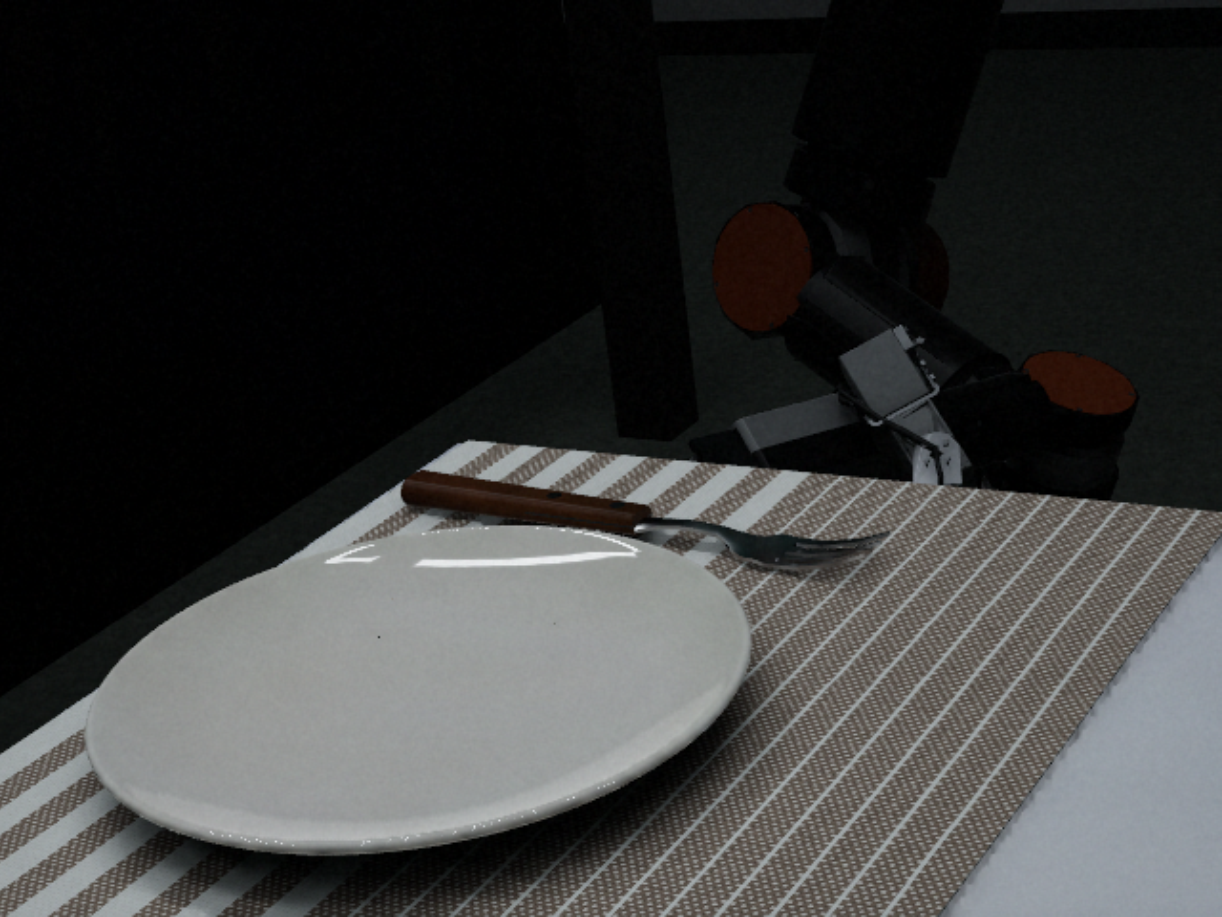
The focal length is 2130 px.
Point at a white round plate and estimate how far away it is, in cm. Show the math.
Pixel: (409, 746)
Opposite edges: (87, 756), (748, 624)
Apparent size = √((748 − 87)² + (756 − 624)²) = 674 px
Real size ≈ 20.1 cm
Depth = focal length × real size ÷ apparent size = 2130 × 20.1 ÷ 674 = 63.5 cm
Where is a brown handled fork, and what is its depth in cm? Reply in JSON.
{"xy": [453, 497], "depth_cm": 80.0}
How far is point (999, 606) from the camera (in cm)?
67.5
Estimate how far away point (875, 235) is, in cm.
140.2
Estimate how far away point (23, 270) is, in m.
1.989
